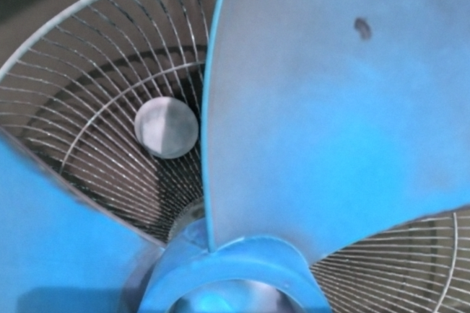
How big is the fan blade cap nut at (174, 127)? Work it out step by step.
Real size ≈ 4.8 cm
Edges: (134, 127), (198, 127)
Apparent size = 198 − 134 = 64 px
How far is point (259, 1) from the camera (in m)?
0.071
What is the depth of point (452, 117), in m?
0.097
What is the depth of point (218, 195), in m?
0.082
